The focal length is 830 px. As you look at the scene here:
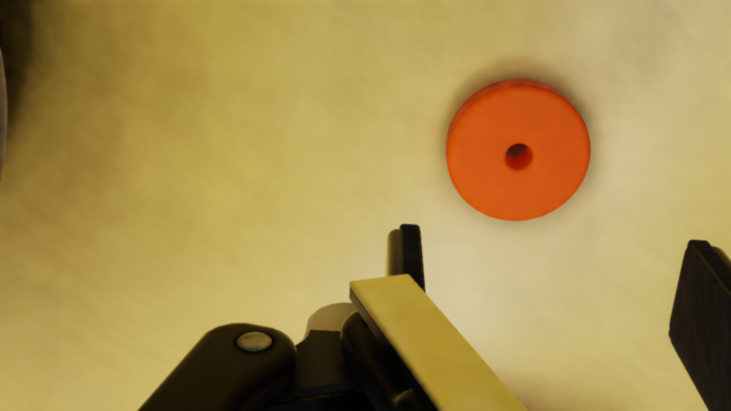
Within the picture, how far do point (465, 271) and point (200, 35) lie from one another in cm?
9.7

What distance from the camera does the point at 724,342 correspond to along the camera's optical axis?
0.143 m

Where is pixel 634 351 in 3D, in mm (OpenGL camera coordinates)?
(78, -43, -243)

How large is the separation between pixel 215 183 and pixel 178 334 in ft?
0.165

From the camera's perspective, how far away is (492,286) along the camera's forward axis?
23.7cm

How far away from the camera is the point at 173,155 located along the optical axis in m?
0.226

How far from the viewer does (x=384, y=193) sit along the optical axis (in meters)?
0.228

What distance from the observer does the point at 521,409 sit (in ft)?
0.304

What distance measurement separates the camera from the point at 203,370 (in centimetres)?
11.0

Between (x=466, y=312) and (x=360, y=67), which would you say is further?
(x=466, y=312)

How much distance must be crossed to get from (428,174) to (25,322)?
0.421 feet

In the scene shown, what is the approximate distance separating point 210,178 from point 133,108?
0.090 feet

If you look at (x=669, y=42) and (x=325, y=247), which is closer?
(x=669, y=42)

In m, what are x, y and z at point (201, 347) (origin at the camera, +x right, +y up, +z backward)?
(-0.023, -0.020, -0.116)

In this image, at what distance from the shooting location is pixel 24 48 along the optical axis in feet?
0.713

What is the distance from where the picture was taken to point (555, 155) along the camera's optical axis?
210 millimetres

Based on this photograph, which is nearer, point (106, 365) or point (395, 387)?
point (395, 387)
